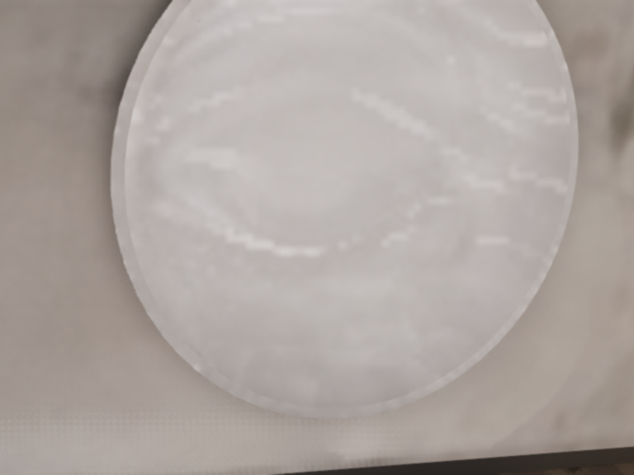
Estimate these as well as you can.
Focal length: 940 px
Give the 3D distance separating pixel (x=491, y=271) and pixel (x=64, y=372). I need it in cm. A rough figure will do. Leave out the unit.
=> 11
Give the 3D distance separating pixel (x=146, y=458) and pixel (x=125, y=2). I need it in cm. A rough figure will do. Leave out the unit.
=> 12
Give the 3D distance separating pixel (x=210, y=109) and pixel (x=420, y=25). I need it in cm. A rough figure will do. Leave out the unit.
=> 6
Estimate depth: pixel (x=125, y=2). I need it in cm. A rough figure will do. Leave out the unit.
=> 21
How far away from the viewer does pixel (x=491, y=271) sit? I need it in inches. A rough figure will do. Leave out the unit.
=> 10
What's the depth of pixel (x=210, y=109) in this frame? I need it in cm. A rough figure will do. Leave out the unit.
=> 22
